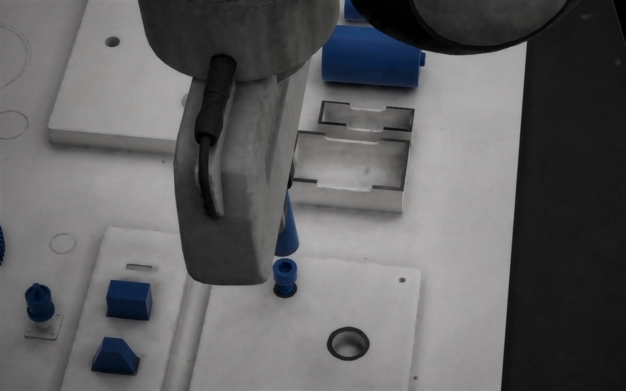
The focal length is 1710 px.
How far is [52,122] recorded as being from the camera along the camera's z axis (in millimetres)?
992

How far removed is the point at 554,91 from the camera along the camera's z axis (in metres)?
1.035

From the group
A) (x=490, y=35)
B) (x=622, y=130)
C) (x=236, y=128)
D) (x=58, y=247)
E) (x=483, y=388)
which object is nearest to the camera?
(x=490, y=35)

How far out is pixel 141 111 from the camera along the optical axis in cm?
99.7

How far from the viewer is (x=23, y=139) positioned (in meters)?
1.002

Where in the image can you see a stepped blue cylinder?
[34, 300]

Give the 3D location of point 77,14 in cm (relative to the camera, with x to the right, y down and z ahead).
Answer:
(-14.7, -11.3, 107.2)

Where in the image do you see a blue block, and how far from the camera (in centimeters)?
[111,350], 86.9 centimeters

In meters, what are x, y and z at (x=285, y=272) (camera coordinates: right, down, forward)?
(-0.015, 0.041, 0.906)

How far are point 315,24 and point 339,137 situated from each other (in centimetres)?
26.6

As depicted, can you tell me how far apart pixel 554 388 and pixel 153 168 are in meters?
0.264

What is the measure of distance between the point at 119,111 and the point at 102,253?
0.103 m

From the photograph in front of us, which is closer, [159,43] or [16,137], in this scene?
[159,43]

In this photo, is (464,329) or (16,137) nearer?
(464,329)

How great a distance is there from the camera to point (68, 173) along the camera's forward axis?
38.76 inches

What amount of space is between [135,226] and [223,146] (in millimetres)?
255

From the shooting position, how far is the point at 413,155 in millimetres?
991

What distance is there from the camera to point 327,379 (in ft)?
2.877

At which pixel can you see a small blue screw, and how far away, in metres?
(283, 268), 0.907 metres

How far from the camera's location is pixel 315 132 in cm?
97.6
